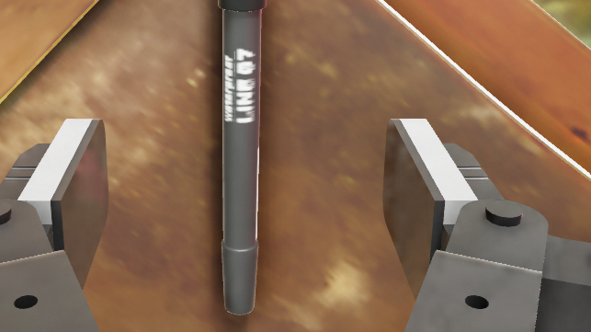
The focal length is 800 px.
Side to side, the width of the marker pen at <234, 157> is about 10mm.
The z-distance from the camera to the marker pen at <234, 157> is 225mm.
